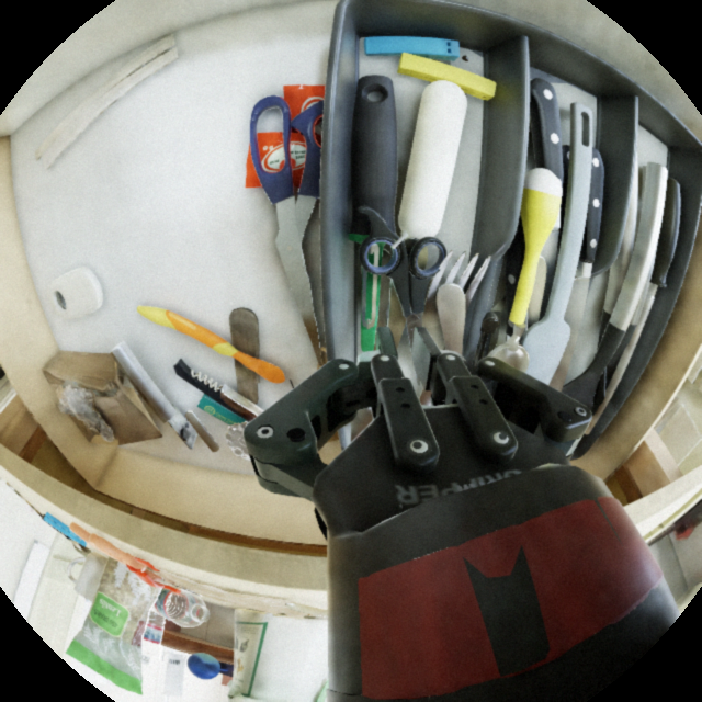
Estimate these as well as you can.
For this image, determine the depth of the yellow handled utensil located at x=540, y=200. Reply in plain English.
I'd say 5.4 inches.
For this image, determine the depth of the grey spatula located at x=547, y=339. Reply in plain English.
I'd say 8.3 inches.
For this image, determine the depth of pixel x=165, y=92. Reply in plain English.
I'd say 5.0 inches.
